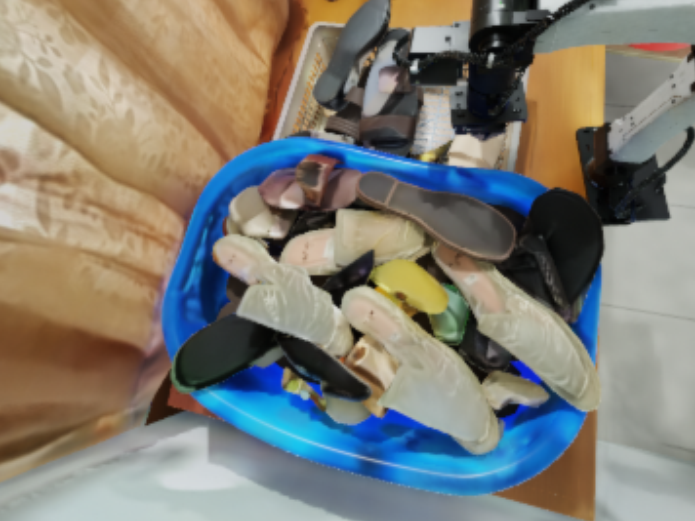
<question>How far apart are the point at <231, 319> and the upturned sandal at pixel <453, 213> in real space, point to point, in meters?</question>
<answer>I'd say 0.364 metres.</answer>
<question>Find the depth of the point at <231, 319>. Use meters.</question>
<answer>It's 0.607 metres away.</answer>
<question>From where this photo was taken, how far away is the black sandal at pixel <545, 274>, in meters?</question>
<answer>About 0.474 metres from the camera.</answer>
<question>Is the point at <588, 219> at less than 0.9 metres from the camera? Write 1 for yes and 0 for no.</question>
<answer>1</answer>
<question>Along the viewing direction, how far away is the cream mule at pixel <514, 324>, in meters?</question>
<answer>It's 0.455 metres away.</answer>
